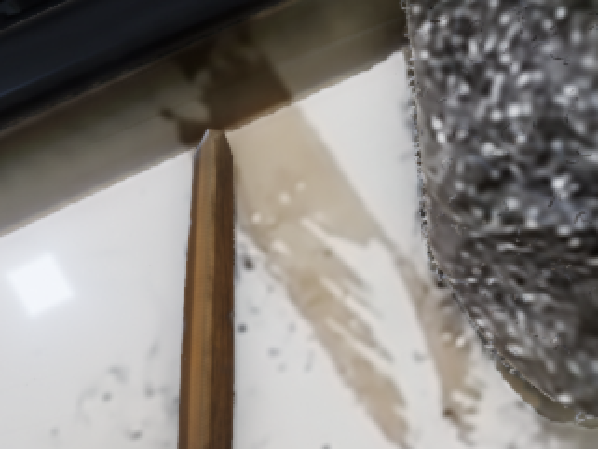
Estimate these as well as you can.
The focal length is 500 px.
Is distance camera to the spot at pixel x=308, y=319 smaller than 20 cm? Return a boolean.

True

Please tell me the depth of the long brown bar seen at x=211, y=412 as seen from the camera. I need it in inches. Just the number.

4.3

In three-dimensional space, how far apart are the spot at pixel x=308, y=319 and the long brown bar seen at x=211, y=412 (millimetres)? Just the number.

37

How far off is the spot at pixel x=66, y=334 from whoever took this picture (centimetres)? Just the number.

12.0

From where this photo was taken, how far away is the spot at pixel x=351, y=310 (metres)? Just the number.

0.137

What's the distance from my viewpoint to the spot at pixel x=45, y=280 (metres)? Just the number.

0.122

